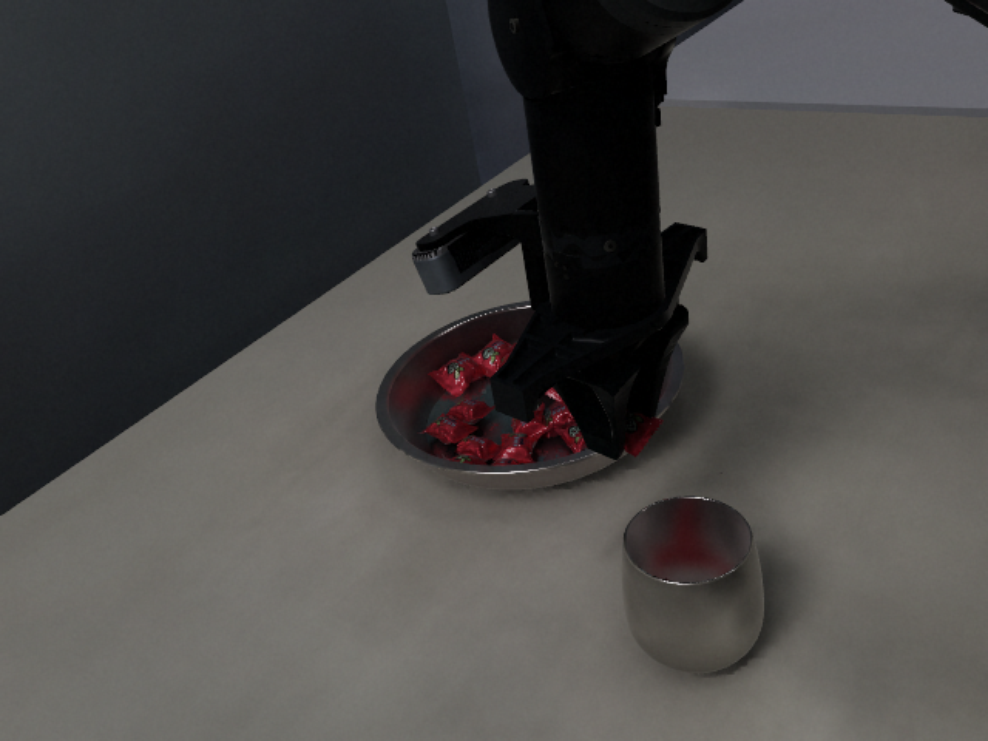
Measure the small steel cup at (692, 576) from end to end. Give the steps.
Actual span ≈ 9.2 cm
Edge pixels: (692, 495), (692, 672)
Apparent span = 672 − 495 = 177 px
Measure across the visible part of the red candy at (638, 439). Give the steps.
Actual span ≈ 2.4 cm
Edge pixels: (634, 455), (645, 415)
Apparent span = √((645 − 634)² + (455 − 415)²) = 41 px
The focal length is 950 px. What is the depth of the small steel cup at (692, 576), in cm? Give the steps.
Depth = focal length × actual span ÷ apparent span = 950 × 9.2 ÷ 177 = 49.4 cm
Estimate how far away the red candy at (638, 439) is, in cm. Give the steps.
Depth = focal length × actual span ÷ apparent span = 950 × 2.4 ÷ 41 = 55.6 cm
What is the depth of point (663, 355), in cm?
49.6
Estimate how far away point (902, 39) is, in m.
1.355
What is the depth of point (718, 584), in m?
0.463
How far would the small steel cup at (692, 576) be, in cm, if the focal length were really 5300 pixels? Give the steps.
Depth = focal length × actual span ÷ apparent span = 5300 × 9.2 ÷ 177 = 275.5 cm
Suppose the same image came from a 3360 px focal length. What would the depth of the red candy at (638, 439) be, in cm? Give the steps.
Depth = focal length × actual span ÷ apparent span = 3360 × 2.4 ÷ 41 = 196.7 cm
